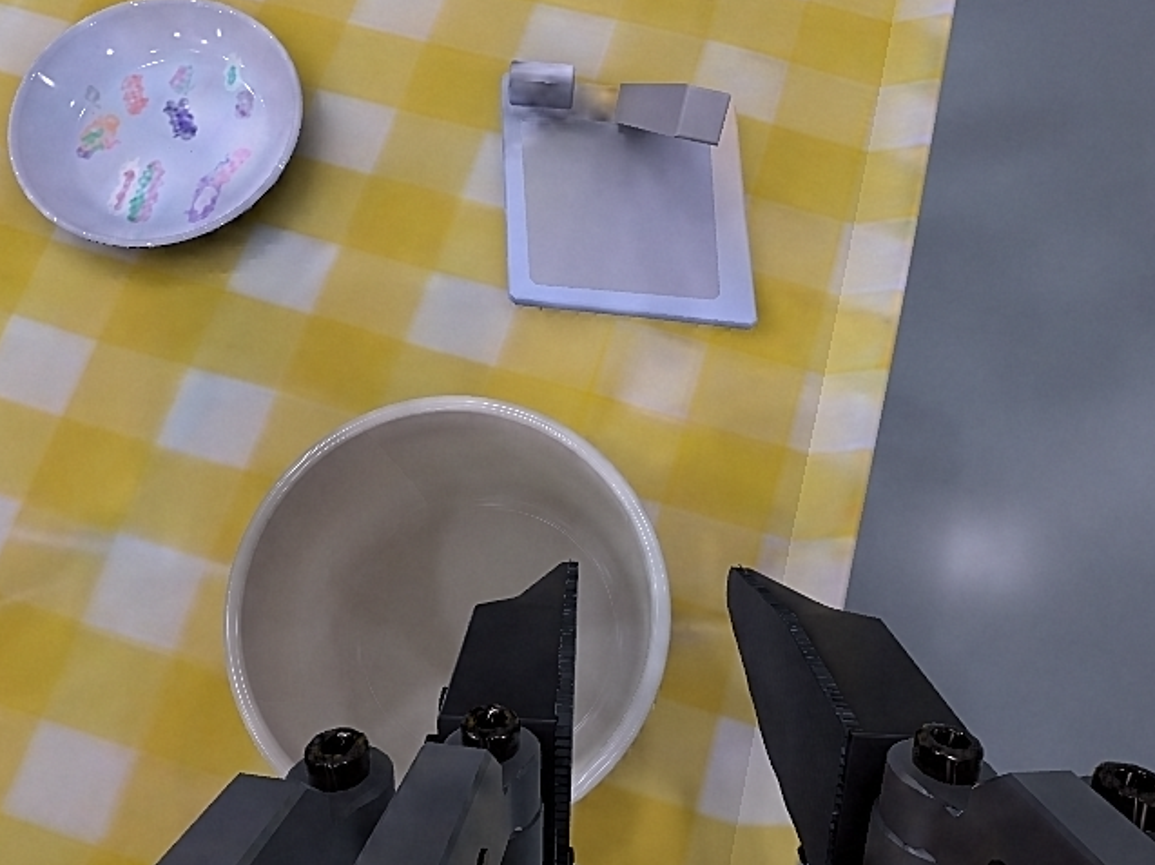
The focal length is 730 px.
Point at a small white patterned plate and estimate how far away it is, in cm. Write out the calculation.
Pixel: (95, 156)
Edges: (12, 168), (297, 74)
Apparent span = √((297 - 12)² + (168 - 74)²) = 300 px
Actual span ≈ 9.4 cm
Depth = focal length · actual span / apparent span = 730 · 9.4 / 300 = 22.9 cm
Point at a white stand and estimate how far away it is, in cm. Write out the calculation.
Pixel: (666, 218)
Edges: (504, 180), (744, 206)
Apparent span = √((744 - 504)² + (206 - 180)²) = 241 px
Actual span ≈ 7.9 cm
Depth = focal length · actual span / apparent span = 730 · 7.9 / 241 = 23.9 cm
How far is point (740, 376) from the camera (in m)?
0.227
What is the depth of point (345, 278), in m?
0.235
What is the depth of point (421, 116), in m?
0.248
